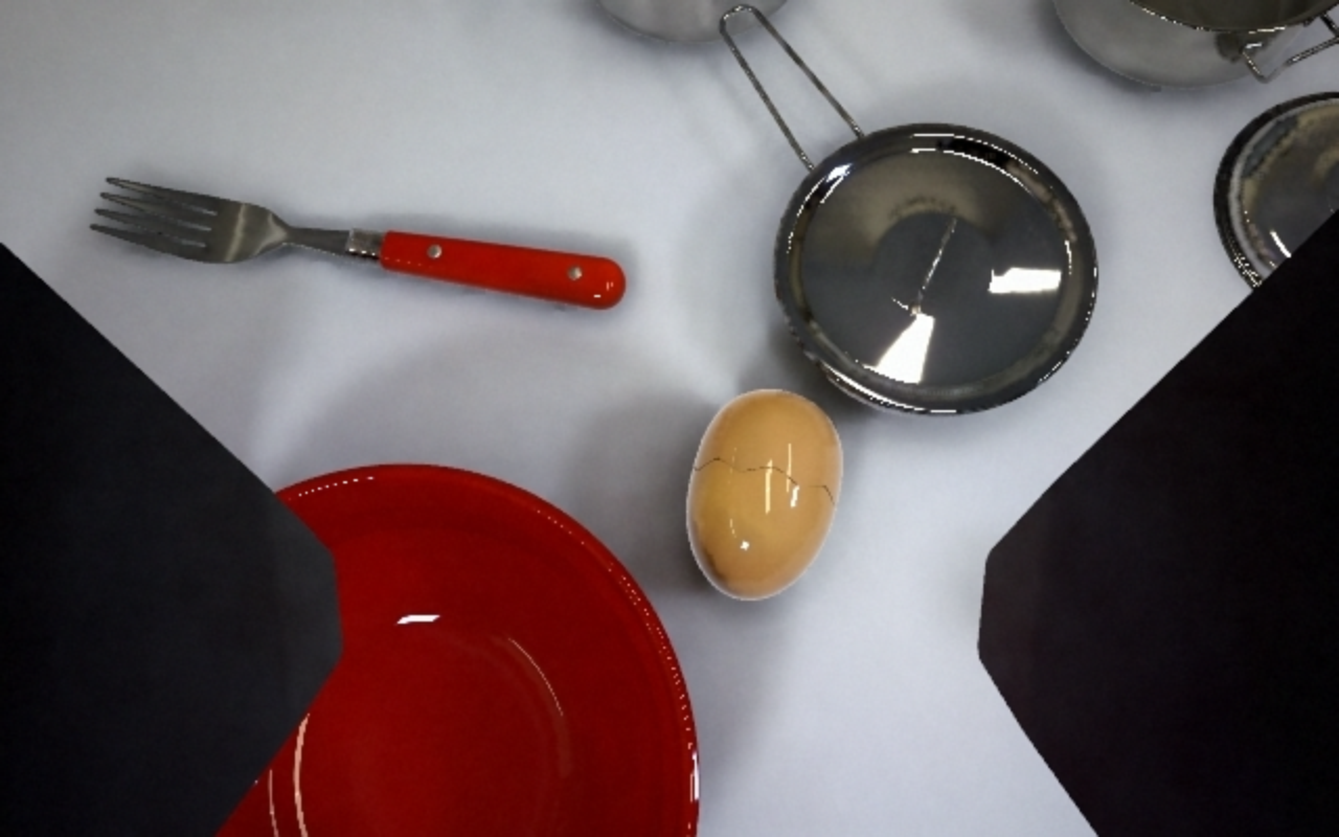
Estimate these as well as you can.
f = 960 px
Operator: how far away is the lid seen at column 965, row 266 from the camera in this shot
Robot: approx. 299 mm
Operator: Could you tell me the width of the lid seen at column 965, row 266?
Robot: approx. 99 mm
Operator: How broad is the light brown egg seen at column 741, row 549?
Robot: approx. 39 mm
